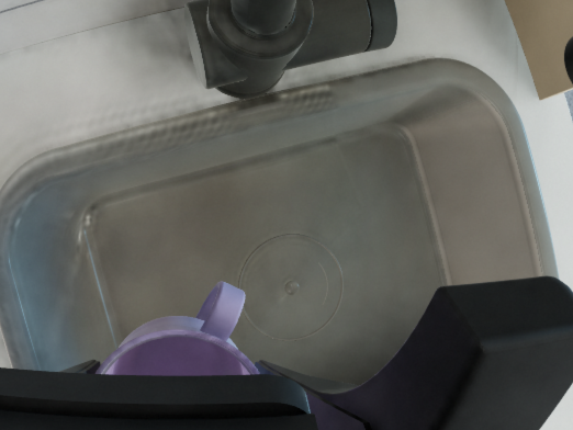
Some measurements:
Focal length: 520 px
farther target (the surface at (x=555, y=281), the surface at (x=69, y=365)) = The surface at (x=69, y=365)
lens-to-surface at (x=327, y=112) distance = 0.206 m
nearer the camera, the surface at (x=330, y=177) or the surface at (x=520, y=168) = The surface at (x=520, y=168)
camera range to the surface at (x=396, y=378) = 0.067 m
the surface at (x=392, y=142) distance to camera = 0.281 m
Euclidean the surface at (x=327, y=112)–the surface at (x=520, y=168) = 0.096 m
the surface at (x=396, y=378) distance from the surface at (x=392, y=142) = 0.228 m
